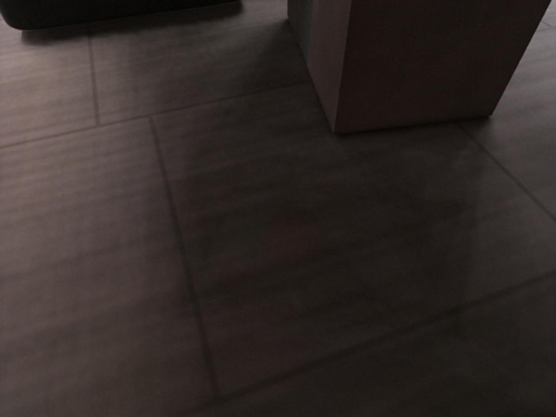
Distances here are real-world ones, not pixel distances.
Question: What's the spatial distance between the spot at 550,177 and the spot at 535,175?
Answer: 2.2 cm

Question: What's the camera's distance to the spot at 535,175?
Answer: 59.0 cm

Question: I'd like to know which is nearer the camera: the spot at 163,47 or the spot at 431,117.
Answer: the spot at 431,117

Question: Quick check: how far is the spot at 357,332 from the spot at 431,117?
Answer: 40.6 cm

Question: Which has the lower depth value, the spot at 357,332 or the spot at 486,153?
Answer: the spot at 357,332

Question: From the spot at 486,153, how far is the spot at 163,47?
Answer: 67.9 cm

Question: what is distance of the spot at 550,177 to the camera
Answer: 58.7 cm

